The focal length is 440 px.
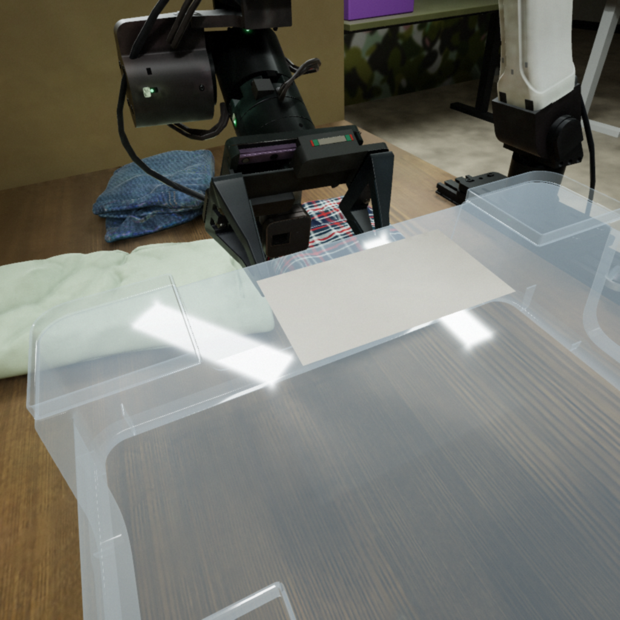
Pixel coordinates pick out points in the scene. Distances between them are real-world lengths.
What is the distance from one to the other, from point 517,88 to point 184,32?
1.131ft

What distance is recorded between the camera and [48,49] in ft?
2.391

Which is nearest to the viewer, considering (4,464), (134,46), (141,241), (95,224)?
(134,46)

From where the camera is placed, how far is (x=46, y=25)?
2.332 feet

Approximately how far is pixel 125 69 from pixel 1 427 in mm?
319

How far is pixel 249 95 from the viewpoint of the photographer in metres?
0.321

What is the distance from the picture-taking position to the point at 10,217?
0.722m

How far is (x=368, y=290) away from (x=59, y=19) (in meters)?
0.787

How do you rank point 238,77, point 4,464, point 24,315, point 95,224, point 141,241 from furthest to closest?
point 95,224, point 141,241, point 24,315, point 4,464, point 238,77

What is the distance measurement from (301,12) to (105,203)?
1.767 ft

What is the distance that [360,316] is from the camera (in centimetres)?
22.7

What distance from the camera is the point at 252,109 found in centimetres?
32.0

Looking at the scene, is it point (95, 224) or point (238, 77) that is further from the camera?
point (95, 224)

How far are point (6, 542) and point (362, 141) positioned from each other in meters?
0.385

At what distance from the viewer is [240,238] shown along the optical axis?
29.1 centimetres

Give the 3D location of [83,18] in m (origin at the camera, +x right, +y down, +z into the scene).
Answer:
(-0.370, -0.476, 0.725)

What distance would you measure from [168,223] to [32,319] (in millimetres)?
256

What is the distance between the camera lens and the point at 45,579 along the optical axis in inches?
11.58

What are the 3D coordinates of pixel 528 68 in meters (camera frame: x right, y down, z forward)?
(0.217, -0.240, 0.440)

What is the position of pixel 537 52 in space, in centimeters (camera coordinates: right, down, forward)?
(22.0, -24.9, 42.8)

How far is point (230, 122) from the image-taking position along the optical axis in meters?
0.912

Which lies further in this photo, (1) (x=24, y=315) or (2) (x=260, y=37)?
(1) (x=24, y=315)

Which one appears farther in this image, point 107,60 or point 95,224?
point 107,60
